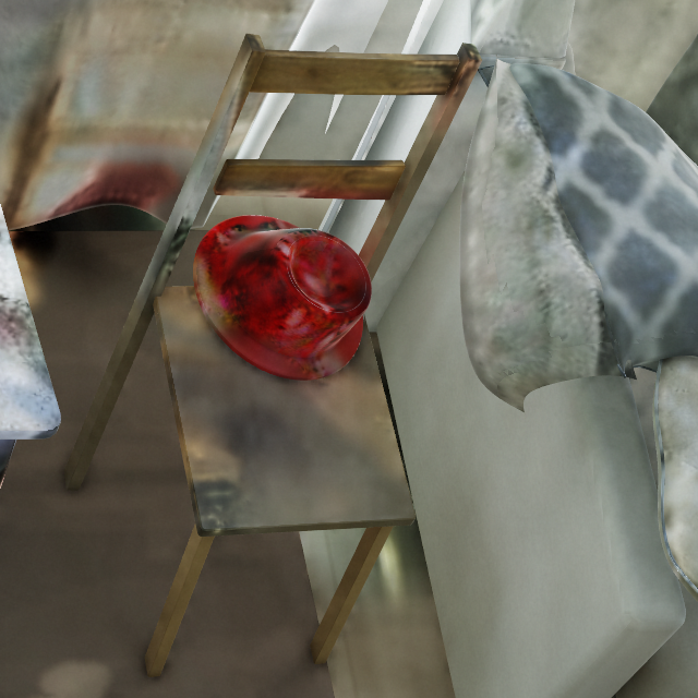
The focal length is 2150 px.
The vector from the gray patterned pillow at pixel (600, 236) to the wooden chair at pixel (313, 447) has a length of 0.44 m.
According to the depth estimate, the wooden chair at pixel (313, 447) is 2.52 m from the camera.
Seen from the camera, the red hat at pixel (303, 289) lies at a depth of 2.52 m.
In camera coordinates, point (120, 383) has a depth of 2.66 m.
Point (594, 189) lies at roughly 2.35 m from the camera.
